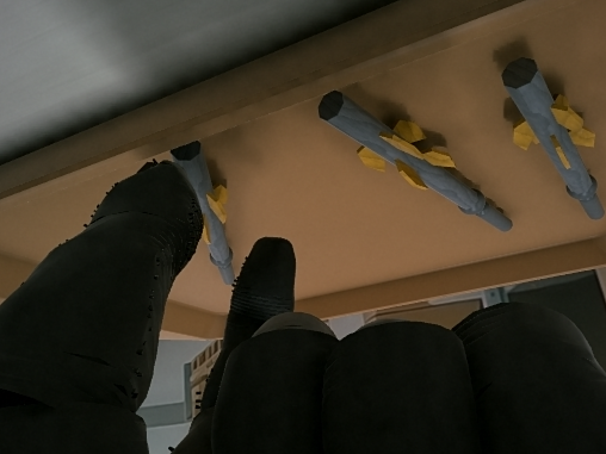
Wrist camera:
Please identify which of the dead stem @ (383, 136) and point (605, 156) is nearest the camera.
the dead stem @ (383, 136)
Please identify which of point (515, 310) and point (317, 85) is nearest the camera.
point (515, 310)
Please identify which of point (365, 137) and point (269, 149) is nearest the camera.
point (365, 137)
